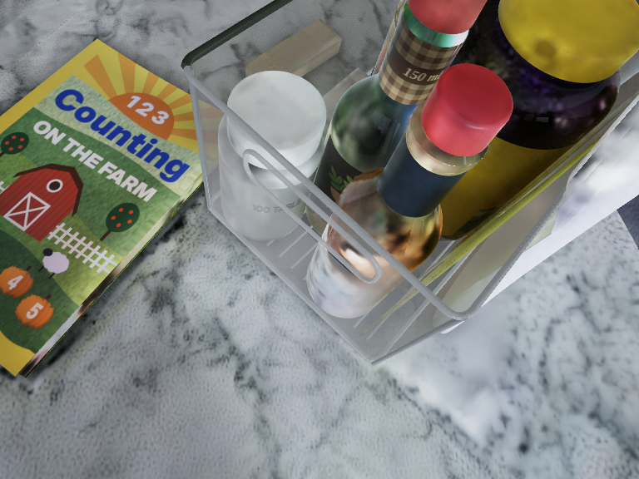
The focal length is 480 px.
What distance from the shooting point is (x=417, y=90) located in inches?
7.35

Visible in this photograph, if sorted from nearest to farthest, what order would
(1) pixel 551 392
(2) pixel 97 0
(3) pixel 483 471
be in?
(3) pixel 483 471 < (1) pixel 551 392 < (2) pixel 97 0

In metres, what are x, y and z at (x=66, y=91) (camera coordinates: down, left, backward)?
(-0.097, 0.166, -0.312)

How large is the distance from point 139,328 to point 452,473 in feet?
0.644

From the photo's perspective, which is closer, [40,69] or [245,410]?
[245,410]

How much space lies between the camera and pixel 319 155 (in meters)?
0.238

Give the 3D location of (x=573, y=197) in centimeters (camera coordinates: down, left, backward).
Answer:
(-1.4, -8.7, -16.3)

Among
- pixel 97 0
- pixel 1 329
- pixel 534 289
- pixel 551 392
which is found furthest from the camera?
pixel 97 0

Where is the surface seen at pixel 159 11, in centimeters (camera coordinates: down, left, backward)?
(-17.3, 12.2, -36.2)

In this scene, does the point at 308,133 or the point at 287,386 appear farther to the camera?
the point at 287,386

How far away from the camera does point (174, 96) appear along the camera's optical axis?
1.046ft

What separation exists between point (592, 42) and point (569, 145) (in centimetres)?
4.9

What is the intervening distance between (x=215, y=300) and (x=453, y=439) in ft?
0.531

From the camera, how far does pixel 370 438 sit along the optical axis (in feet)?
0.887

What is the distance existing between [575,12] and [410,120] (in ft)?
0.303

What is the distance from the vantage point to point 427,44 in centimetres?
16.5

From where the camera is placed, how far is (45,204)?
0.279 meters

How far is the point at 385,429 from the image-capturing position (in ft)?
0.897

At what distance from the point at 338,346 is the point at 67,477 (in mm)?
156

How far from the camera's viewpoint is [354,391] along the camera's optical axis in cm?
27.9

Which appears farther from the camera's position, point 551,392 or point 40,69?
point 40,69

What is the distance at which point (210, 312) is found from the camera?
282mm

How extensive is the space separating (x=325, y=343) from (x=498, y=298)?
122mm
